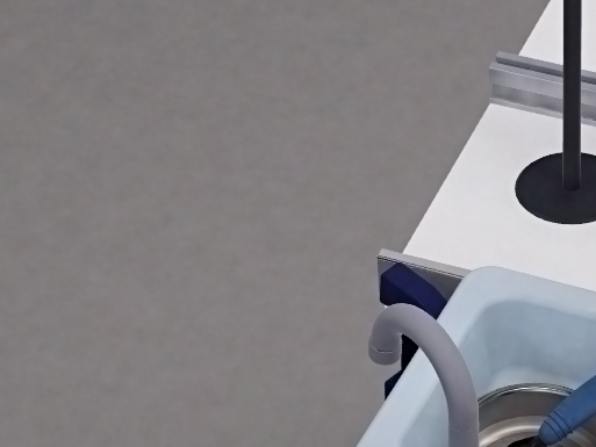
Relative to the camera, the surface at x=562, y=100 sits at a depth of 319 centimetres.
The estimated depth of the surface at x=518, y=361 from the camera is 295 centimetres.
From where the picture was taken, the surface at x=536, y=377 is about 295 centimetres away.
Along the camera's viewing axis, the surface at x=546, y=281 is 293 centimetres out.
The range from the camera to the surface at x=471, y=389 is 267 centimetres.
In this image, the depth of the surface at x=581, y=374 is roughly 293 centimetres.
